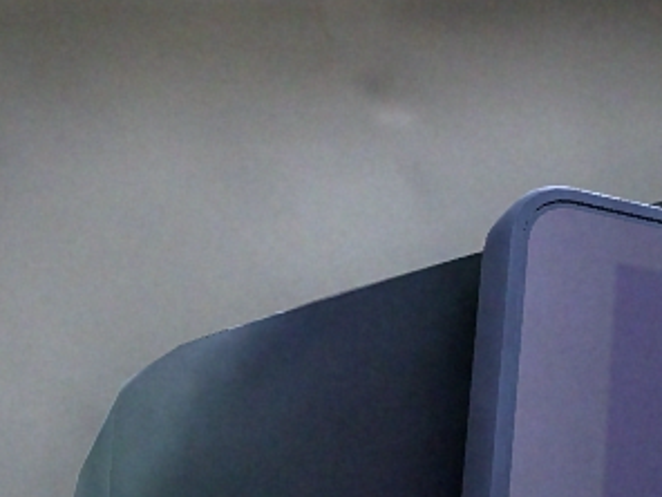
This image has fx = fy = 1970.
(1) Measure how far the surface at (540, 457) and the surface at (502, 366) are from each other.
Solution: About 1.2 cm.
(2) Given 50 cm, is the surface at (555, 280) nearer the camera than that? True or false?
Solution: True.
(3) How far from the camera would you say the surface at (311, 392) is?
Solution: About 24.7 cm.
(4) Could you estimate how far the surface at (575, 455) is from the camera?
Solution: About 24.0 cm.
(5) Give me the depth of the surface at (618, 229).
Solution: About 25.3 cm.
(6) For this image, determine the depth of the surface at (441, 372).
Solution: About 25.3 cm.
